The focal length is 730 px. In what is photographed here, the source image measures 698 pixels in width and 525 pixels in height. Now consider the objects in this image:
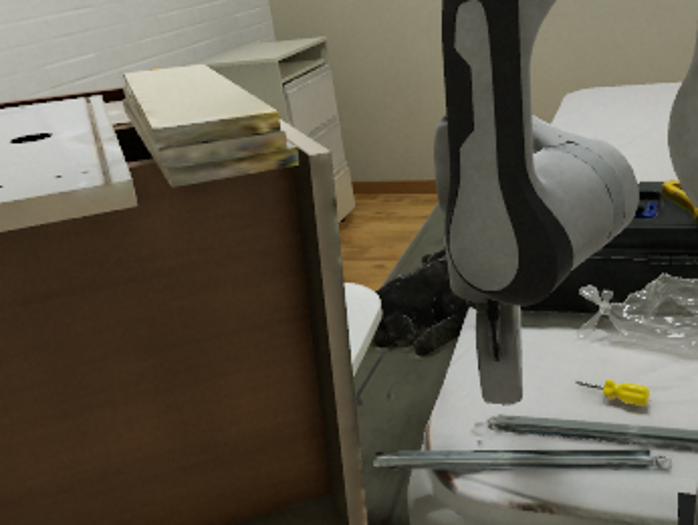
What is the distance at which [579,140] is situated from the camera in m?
0.585

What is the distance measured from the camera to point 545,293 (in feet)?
1.734

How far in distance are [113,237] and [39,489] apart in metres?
0.202

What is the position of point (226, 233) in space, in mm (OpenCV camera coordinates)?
(-89, -22, 532)

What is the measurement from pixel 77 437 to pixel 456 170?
1.121 feet

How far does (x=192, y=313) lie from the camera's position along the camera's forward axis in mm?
544

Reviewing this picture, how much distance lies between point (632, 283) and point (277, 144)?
716 millimetres

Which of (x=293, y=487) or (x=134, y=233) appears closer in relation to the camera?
(x=134, y=233)

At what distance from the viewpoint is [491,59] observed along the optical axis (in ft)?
1.591

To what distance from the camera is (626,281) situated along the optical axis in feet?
3.298

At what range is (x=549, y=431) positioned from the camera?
81.8 centimetres

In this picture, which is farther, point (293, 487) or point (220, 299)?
point (293, 487)

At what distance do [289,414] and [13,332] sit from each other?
0.721 ft

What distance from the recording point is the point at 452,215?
54.4 cm

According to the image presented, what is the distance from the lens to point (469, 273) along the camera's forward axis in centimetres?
54.0

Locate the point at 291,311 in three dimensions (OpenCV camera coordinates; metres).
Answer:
(-0.045, 0.038, 0.572)
